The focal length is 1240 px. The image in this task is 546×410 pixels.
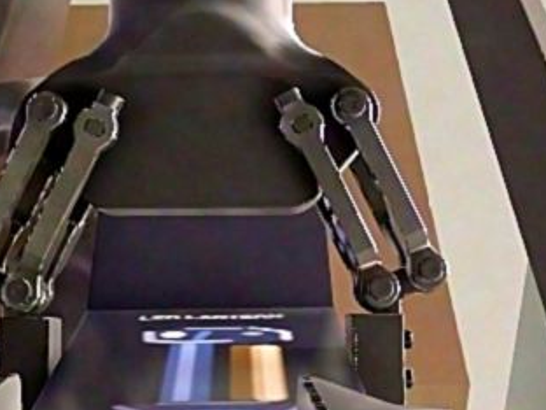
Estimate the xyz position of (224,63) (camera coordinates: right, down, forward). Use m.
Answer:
(-0.012, -0.036, 0.317)

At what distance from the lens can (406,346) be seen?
32.2cm

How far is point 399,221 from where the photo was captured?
30.8 centimetres

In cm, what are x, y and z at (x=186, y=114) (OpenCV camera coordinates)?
(-2.2, -2.3, 31.6)

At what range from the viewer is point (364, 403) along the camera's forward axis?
0.408ft

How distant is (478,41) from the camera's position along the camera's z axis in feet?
5.413

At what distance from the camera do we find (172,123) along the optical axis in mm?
316

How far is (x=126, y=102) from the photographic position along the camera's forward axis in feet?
1.038

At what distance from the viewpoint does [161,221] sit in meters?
0.410

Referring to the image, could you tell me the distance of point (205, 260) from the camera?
1.299 ft

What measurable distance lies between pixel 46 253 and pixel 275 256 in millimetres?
108

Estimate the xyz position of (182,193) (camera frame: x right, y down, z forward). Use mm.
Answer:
(-23, -3, 314)

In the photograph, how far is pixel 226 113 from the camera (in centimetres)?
31.6
